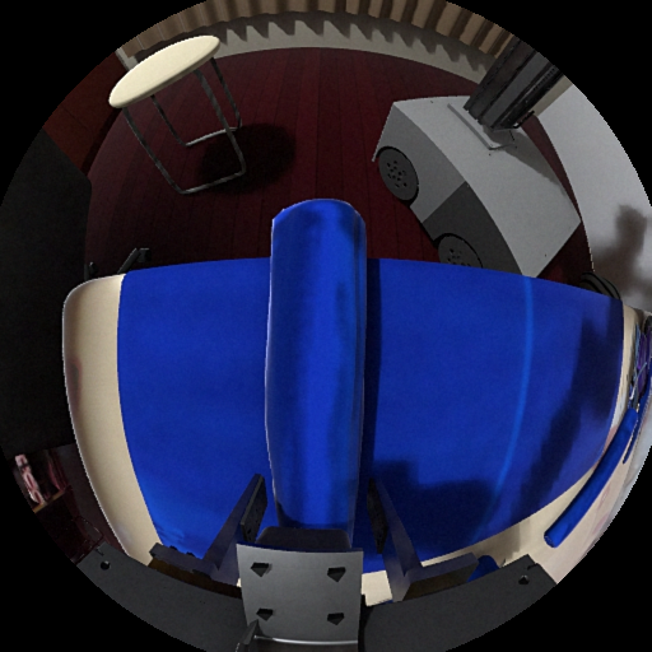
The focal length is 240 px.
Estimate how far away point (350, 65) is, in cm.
73.4
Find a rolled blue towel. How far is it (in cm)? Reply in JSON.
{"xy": [313, 392], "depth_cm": 10.0}
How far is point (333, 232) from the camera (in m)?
0.101
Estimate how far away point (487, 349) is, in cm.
15.3
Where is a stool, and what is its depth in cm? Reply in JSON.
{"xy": [234, 108], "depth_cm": 57.3}
